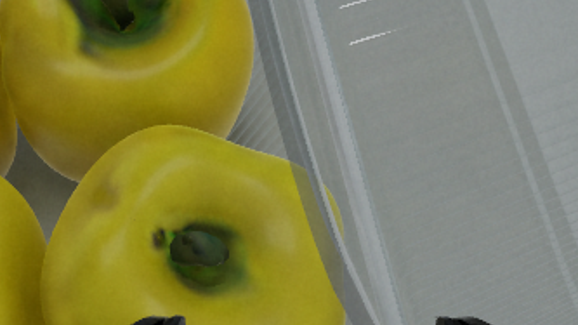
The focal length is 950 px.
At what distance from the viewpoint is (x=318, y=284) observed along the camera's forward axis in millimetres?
231

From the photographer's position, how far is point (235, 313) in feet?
0.73

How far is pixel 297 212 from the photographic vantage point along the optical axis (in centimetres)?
23.8

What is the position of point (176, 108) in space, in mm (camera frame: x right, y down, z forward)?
(-32, -15, 268)

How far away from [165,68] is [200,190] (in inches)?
1.82

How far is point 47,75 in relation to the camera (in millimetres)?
260

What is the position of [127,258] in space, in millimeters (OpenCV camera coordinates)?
(-38, 22, 221)

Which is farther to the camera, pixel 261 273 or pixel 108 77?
pixel 108 77

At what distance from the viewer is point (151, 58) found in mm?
265

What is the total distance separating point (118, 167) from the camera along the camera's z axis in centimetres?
23.5

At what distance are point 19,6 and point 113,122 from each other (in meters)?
0.04

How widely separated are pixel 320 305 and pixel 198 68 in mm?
80

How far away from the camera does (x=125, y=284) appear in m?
0.22

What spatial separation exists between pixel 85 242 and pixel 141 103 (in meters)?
0.05

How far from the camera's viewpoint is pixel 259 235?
0.774 feet
